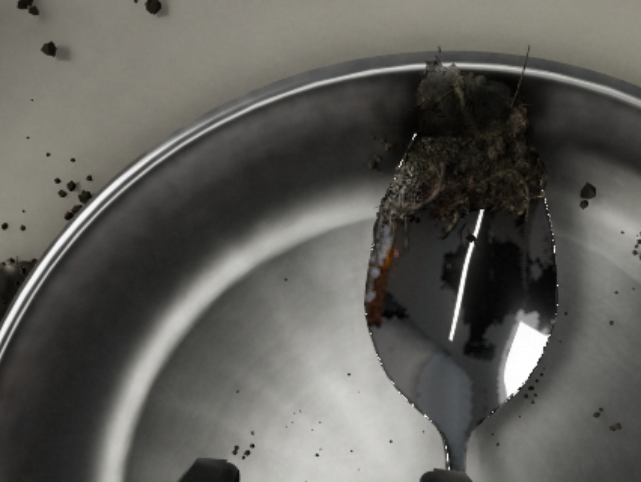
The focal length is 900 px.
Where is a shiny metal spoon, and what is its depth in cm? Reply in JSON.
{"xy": [453, 305], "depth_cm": 19.3}
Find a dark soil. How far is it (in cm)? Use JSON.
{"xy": [500, 166], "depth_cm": 17.7}
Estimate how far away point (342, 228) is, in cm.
19.3
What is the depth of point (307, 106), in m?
0.179
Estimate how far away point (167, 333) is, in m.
0.195
